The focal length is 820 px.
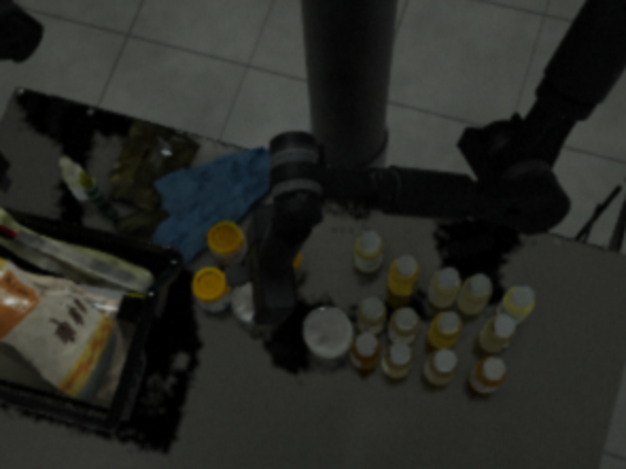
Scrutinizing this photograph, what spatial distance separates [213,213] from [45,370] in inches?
15.03

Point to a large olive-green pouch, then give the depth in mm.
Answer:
(147, 164), 1359 mm

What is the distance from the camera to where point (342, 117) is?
5.279 feet

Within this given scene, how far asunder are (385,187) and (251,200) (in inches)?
15.45

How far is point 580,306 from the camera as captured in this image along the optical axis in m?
1.270

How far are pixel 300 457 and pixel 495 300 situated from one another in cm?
38.2

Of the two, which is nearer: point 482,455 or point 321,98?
point 482,455

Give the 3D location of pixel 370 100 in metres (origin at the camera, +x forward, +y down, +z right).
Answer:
(1.569, -0.247, 0.105)

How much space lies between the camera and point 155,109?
2.832 m

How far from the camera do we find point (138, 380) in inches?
48.58

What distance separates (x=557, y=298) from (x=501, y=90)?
5.391 feet

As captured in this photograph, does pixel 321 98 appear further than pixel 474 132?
Yes

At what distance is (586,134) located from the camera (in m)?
2.733

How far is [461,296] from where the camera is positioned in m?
1.230

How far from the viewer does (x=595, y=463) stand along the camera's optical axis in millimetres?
1192

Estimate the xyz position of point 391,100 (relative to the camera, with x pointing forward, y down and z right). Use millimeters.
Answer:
(2804, -441, 258)

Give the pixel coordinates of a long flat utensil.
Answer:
(85, 259)

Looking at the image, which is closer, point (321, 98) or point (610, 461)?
point (321, 98)

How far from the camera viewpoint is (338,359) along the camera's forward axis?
1.256 meters
